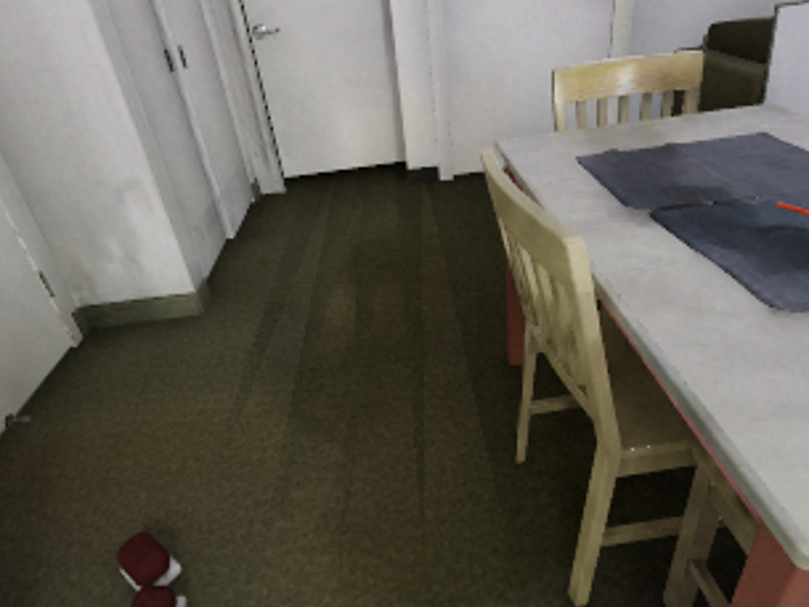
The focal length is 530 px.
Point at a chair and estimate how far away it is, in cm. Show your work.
Location: (637, 404)
Opposite edges: (487, 148), (644, 540)
Span in the image = √((644 - 487)² + (540 - 148)²) = 422 px
True span ≈ 81.5 cm
Depth = focal length · true span / span in the image = 530 · 81.5 / 422 = 102.4 cm
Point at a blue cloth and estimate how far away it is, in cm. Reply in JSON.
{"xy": [799, 266], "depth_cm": 77.4}
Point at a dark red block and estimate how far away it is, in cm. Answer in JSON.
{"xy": [149, 571], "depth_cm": 123.0}
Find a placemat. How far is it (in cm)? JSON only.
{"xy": [664, 173], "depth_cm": 112.2}
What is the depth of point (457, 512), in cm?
134.3
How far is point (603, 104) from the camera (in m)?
1.553
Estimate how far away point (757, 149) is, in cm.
116.9
